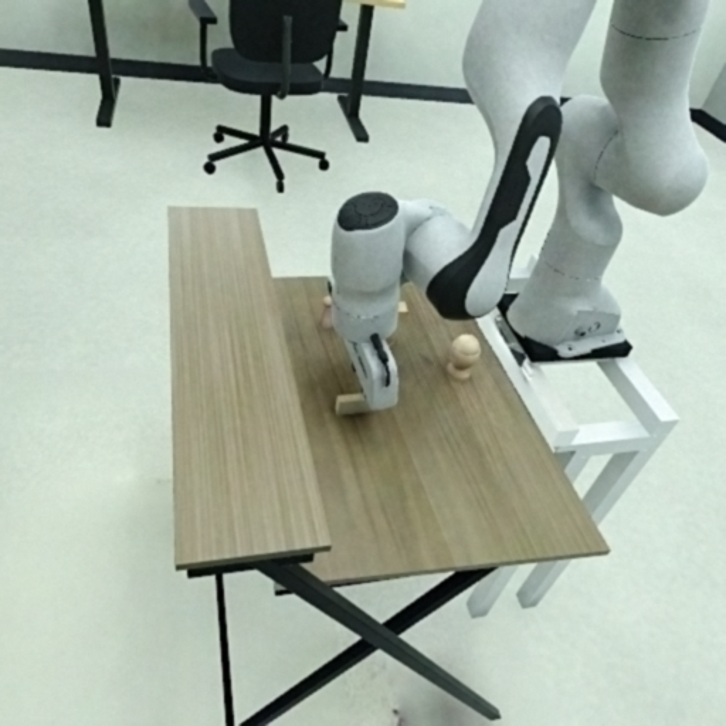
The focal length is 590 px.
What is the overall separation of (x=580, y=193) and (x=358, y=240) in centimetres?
45.0

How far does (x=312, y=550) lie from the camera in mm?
592

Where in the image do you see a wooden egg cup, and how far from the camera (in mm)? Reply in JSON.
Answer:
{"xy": [455, 367], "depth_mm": 993}

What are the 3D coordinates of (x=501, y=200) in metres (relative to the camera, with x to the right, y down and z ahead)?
(0.147, -0.173, 0.627)

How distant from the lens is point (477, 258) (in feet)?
2.145

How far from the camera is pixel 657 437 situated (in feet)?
3.400

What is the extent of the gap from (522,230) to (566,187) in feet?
1.031

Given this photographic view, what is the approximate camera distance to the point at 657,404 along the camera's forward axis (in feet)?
3.380

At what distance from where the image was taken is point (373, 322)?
2.434ft

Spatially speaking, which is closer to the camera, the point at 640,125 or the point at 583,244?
the point at 640,125

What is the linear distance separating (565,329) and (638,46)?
0.450m

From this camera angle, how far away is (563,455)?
1039mm

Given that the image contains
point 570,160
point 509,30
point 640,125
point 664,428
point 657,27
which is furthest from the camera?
point 664,428

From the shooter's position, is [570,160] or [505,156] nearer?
[505,156]

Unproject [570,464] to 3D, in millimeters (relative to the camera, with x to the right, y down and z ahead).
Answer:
(363, 177, 1030)

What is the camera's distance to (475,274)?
65.9 cm

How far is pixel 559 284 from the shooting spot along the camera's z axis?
0.994m

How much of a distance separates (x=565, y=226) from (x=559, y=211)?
27 millimetres
